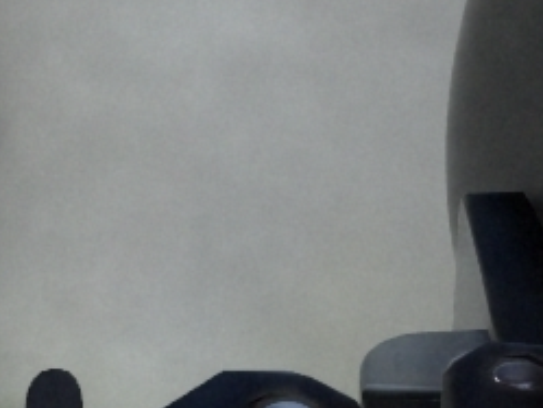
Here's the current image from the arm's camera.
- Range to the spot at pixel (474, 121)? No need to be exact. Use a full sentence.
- From where the picture was taken, the spot at pixel (474, 121) is about 19 cm away.
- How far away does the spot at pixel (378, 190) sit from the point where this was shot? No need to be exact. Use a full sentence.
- The spot at pixel (378, 190) sits 39 cm from the camera.
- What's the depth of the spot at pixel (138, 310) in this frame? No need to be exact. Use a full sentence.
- The camera is separated from the spot at pixel (138, 310) by 39 cm.
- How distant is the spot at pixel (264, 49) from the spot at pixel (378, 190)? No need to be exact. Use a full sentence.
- The distance separating the spot at pixel (378, 190) and the spot at pixel (264, 49) is roughly 5 cm.
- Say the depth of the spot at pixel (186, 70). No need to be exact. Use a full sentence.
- Relative to the camera, the spot at pixel (186, 70) sits at a depth of 37 cm.
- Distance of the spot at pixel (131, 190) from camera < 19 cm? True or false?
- false
